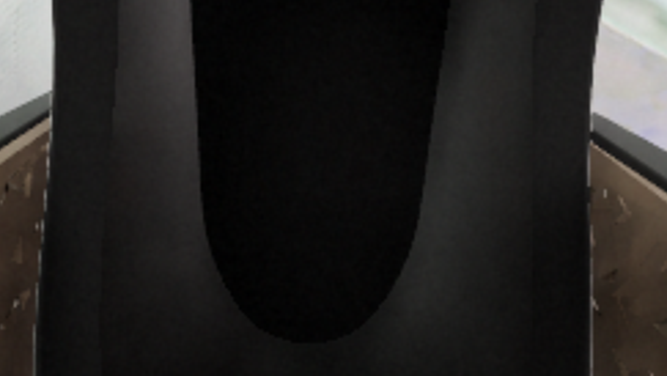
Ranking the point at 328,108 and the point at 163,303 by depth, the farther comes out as the point at 328,108.
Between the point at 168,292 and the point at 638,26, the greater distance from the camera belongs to the point at 638,26.
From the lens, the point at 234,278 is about 12.9 centimetres away.
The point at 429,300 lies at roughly 9.7 centimetres from the camera.
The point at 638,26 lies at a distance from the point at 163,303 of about 25.3 centimetres.
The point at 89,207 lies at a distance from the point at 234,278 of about 7.7 centimetres.
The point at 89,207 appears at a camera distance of 5.5 centimetres.
